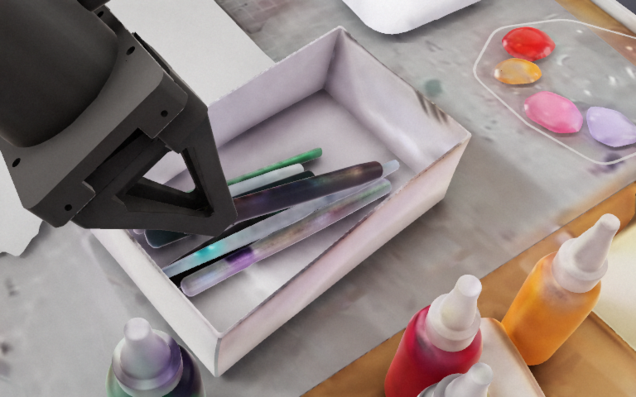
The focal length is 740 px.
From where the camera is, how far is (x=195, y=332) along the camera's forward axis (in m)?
0.328

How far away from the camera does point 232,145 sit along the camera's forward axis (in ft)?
1.409

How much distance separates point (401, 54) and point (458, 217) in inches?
5.16

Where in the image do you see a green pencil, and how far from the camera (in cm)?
(308, 157), 42.0 cm

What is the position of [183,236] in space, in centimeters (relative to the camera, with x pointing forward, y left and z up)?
(38.3, 7.0, -2.0)

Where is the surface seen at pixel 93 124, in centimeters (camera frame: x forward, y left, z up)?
(25.0, 7.6, 2.5)

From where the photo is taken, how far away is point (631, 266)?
41.0cm

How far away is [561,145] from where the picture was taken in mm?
457

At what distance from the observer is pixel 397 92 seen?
40.4 centimetres

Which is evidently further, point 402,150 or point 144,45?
point 402,150

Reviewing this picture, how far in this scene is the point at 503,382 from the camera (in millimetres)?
346

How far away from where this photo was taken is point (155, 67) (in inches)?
9.79

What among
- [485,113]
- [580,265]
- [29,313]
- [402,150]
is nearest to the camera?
[580,265]

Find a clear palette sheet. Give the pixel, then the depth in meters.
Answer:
[550,75], 0.489 meters

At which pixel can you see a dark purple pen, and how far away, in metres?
[314,187], 0.364 metres

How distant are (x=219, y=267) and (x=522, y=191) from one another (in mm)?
185

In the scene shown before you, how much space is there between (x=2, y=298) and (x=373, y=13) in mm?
286

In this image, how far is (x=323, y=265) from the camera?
34.4 centimetres

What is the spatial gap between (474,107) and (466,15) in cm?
8.6

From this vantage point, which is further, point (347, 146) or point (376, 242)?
point (347, 146)

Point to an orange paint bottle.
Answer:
(537,329)
